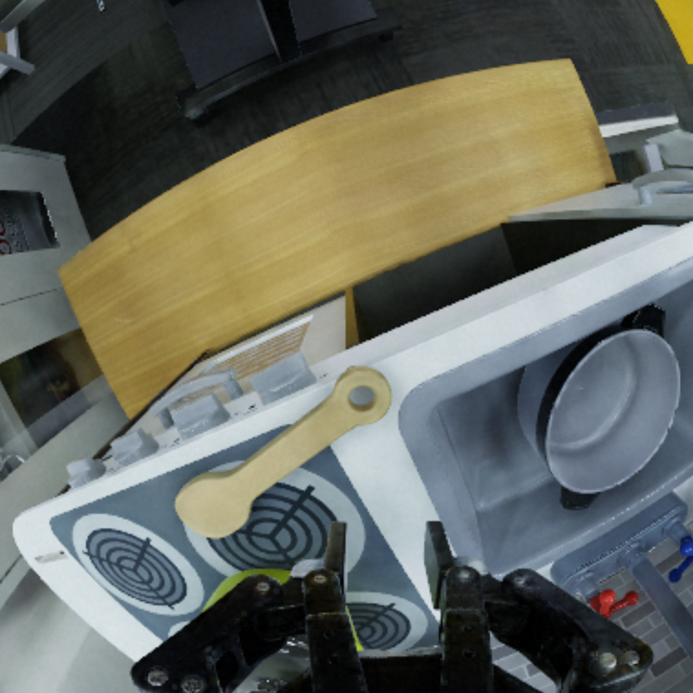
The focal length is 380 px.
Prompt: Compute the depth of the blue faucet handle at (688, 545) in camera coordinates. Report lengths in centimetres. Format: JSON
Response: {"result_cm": 16.0}

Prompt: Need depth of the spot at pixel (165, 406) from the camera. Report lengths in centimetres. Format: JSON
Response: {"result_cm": 31.8}

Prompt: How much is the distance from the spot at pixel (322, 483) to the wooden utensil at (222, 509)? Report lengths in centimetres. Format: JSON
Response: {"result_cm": 6.1}

